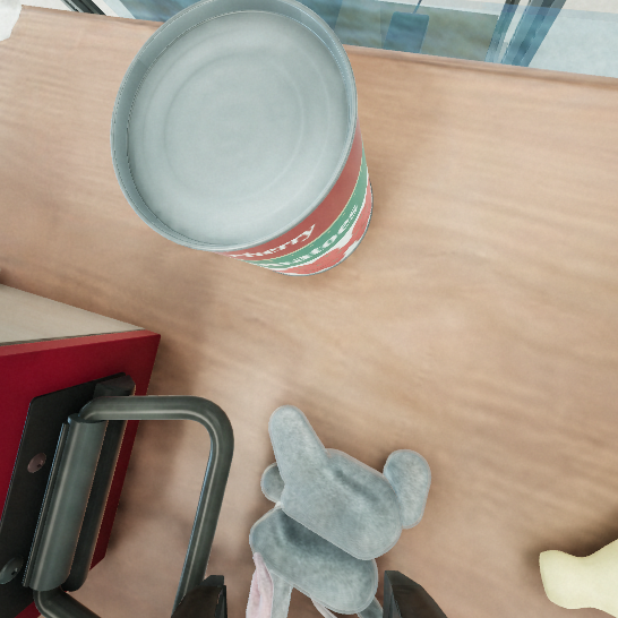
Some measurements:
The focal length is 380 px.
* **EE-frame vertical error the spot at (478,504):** 2.0 centimetres up
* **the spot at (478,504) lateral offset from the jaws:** 6.7 centimetres right
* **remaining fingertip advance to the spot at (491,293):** 2.1 centimetres
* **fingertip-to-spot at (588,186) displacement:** 10.7 centimetres right, 14.2 centimetres up, 1.4 centimetres forward
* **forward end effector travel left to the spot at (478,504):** 2.2 centimetres
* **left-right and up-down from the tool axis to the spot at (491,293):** 7.4 centimetres right, 10.2 centimetres up
